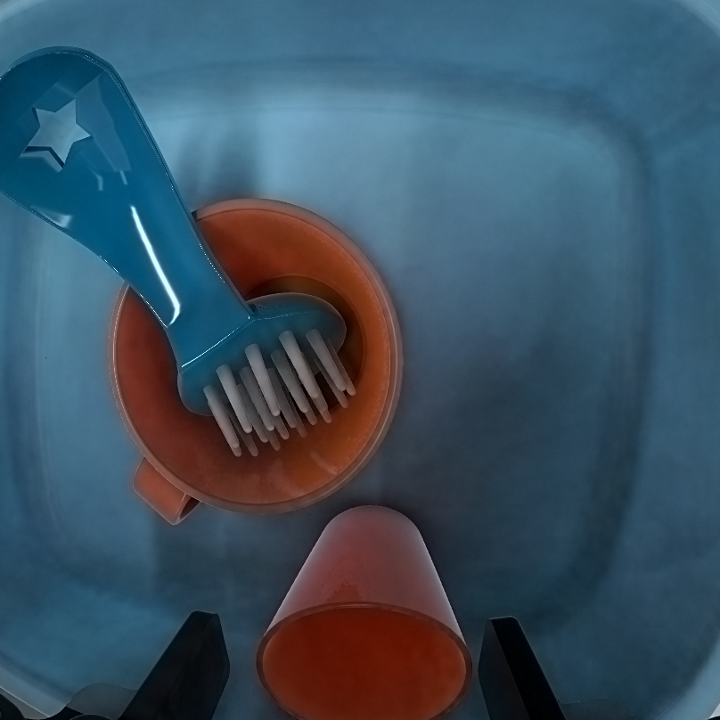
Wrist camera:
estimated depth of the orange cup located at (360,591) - 0.066 m.
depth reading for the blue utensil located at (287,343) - 0.079 m.
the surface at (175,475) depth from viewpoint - 0.076 m.
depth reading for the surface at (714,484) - 0.066 m.
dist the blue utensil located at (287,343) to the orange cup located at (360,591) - 0.047 m.
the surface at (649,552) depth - 0.085 m.
